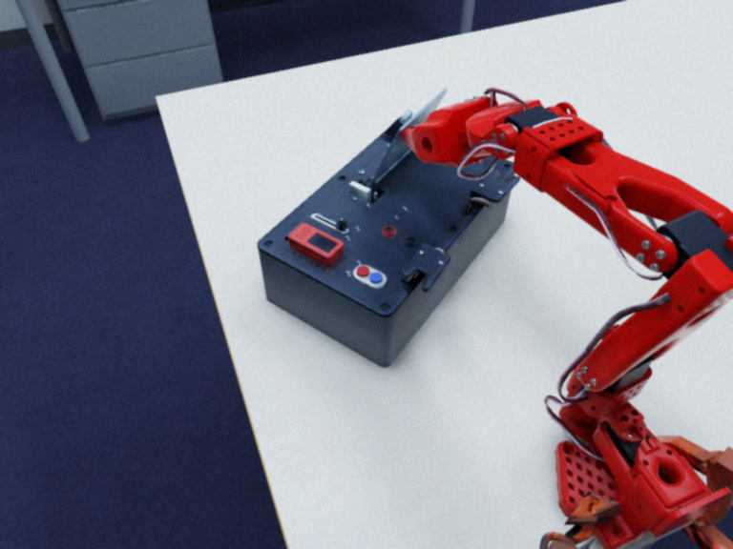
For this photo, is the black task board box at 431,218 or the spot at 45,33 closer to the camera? the black task board box at 431,218
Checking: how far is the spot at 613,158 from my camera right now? approx. 38.8 cm
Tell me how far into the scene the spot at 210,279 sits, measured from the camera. approx. 64.2 cm
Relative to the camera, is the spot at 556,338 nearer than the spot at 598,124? yes
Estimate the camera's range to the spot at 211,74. approx. 207.0 cm
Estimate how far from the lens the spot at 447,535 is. approx. 46.5 cm
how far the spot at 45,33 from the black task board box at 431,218 approx. 168.4 cm
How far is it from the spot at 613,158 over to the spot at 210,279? approx. 42.3 cm
